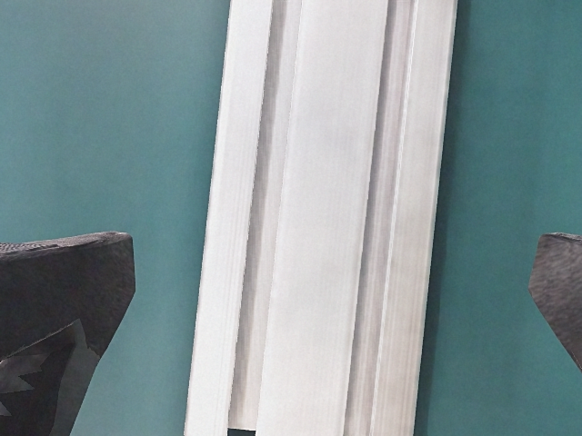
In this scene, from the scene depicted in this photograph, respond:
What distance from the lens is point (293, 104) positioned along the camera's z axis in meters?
0.167

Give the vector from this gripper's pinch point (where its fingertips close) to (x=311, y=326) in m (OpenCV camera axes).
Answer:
(-0.002, 0.022, 0.051)

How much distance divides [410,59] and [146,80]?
0.266ft

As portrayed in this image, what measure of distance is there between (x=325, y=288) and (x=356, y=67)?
5.9 cm

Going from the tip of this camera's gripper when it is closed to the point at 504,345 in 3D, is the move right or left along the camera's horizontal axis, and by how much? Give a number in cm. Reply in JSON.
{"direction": "right", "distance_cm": 5.9}

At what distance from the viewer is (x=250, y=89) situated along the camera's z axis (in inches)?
6.55

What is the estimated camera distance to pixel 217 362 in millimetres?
165

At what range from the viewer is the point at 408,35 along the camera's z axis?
0.582 ft

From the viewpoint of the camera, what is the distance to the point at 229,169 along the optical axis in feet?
0.544

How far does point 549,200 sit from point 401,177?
0.203 feet

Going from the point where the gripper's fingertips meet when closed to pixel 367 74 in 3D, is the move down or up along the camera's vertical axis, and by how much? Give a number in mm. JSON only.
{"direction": "up", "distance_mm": 44}

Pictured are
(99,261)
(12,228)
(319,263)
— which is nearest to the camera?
(99,261)

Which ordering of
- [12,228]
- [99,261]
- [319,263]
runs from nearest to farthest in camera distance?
[99,261] → [319,263] → [12,228]

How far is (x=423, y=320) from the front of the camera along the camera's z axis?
0.167 meters

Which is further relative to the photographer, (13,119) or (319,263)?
(13,119)

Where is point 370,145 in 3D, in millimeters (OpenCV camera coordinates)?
(21, -19, 167)

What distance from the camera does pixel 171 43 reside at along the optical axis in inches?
7.71

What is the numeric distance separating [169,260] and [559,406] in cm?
13.1

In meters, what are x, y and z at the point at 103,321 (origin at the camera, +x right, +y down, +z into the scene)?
(-0.030, 0.017, 0.101)

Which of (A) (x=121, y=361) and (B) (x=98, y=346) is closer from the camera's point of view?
(B) (x=98, y=346)

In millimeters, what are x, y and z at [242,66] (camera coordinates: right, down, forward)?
(-13, -40, 166)

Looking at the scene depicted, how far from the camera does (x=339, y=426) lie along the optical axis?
0.545 ft

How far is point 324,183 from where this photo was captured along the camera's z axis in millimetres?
167

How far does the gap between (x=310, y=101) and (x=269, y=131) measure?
0.63 inches

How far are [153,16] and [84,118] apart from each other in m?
0.038

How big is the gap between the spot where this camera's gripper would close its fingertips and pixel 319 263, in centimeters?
5.1

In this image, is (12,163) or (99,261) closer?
(99,261)
